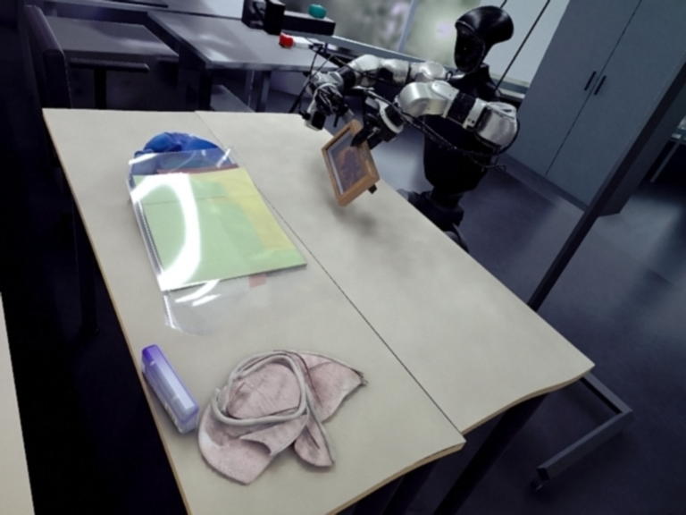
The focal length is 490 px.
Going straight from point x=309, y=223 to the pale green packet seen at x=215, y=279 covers 0.33 m.
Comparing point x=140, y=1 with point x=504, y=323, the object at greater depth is point x=140, y=1.
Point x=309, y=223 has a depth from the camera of 1.13 m.
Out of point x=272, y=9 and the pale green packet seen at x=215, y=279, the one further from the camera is point x=272, y=9.
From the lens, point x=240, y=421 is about 0.64 m away.
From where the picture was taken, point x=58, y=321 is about 1.68 m away.
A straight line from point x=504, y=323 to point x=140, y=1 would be 2.42 m long.
